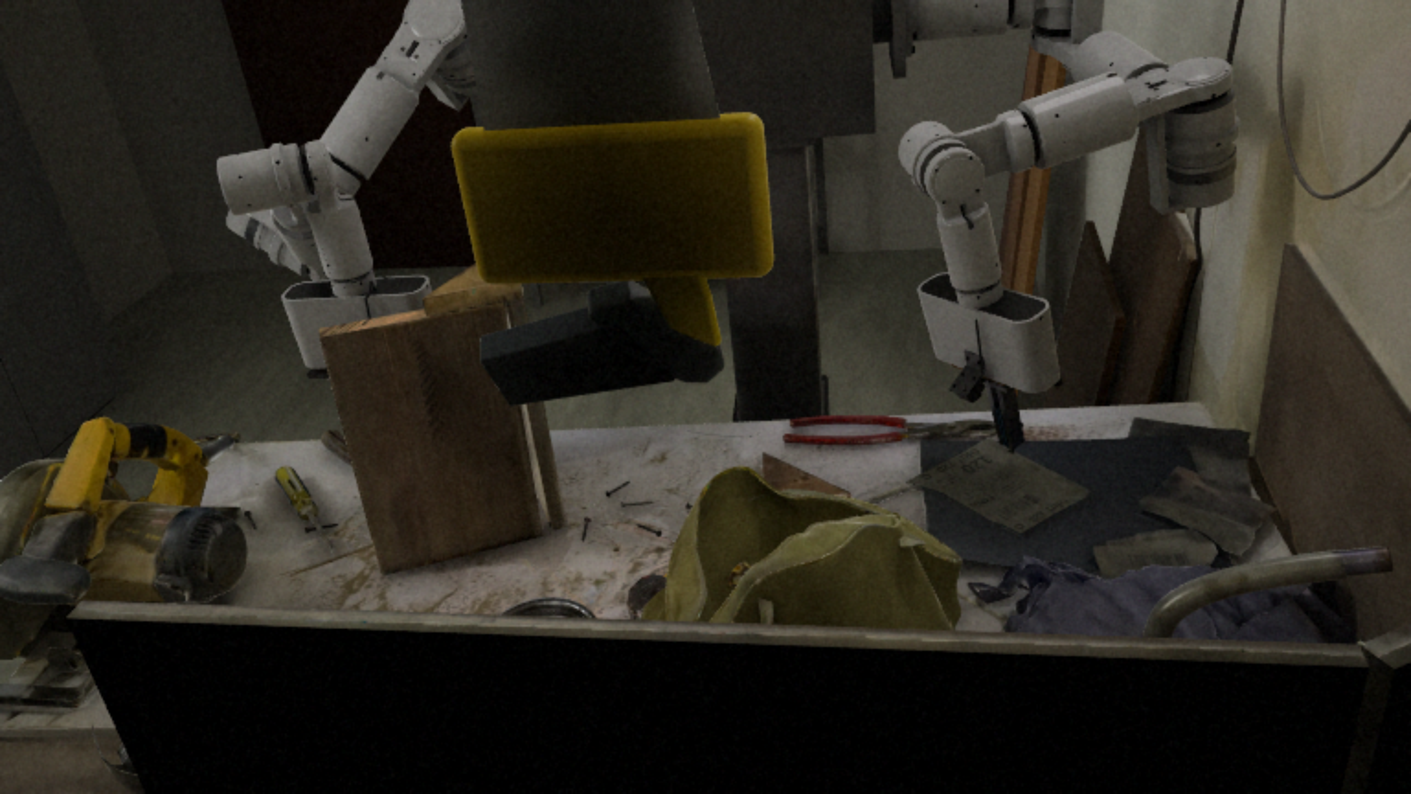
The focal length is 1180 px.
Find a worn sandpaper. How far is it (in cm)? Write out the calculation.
Pixel: (1219, 521)
Edge pixels: (1160, 485), (1254, 531)
Apparent size = sqrt((1254 - 1160)**2 + (531 - 485)**2) = 105 px
Physical size ~ 10.9 cm
Distance = focal length * physical size / apparent size = 1180 * 10.9 / 105 = 122.5 cm
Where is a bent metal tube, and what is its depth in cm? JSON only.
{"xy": [1222, 589], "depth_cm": 88.0}
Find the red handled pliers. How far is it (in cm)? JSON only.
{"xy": [954, 427], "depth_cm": 140.6}
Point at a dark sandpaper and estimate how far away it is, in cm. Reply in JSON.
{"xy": [1230, 449], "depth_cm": 132.2}
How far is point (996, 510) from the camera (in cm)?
126.4
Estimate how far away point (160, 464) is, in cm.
133.9
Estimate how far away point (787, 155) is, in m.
1.52
